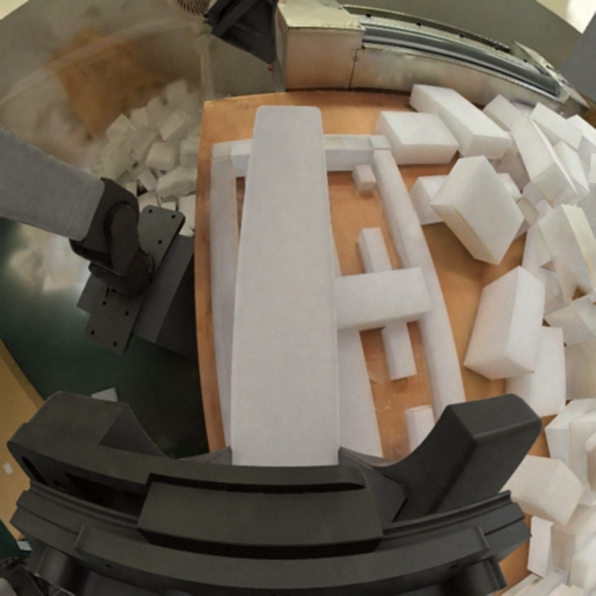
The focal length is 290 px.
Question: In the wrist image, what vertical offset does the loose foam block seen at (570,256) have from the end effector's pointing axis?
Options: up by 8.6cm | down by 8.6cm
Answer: up by 8.6cm

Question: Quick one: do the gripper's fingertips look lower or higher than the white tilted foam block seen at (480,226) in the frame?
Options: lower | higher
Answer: lower

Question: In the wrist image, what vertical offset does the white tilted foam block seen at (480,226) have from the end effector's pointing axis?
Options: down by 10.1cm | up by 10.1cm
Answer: up by 10.1cm

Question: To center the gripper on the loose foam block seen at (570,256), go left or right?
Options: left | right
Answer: right

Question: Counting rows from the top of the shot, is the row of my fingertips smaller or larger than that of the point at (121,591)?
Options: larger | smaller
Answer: smaller

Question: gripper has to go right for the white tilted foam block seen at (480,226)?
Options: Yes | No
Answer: Yes

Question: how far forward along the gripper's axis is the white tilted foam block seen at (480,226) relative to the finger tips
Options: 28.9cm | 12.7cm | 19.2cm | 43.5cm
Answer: 19.2cm

